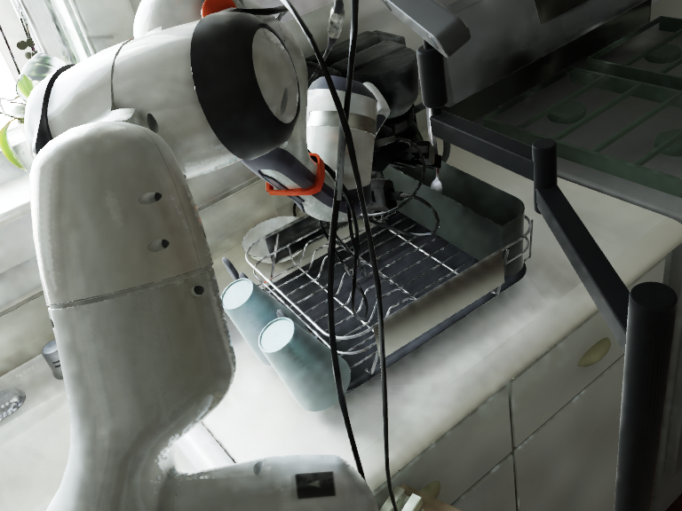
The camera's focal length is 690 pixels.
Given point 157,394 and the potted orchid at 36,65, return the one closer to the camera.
point 157,394

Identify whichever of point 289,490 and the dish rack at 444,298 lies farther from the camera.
the dish rack at 444,298

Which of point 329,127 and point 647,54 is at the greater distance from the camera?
point 647,54

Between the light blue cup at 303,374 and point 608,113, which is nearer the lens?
the light blue cup at 303,374

